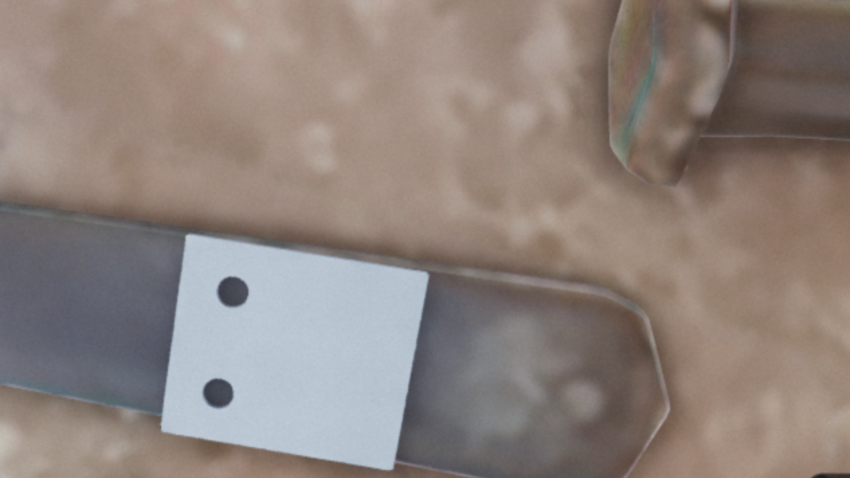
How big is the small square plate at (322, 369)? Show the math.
Physical size ≈ 4.2 cm
Opposite edges: (173, 332), (410, 371)
Size in the image = √((410 - 173)² + (371 - 332)²) = 240 px
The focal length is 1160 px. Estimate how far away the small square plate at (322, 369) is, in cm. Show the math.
Distance = focal length · physical size / size in the image = 1160 · 4.2 / 240 = 20.3 cm
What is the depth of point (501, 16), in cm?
19.6
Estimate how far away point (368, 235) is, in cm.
20.6
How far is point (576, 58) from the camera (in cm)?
19.7
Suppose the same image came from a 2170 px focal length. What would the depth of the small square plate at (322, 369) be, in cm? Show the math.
Distance = focal length · physical size / size in the image = 2170 · 4.2 / 240 = 38.0 cm
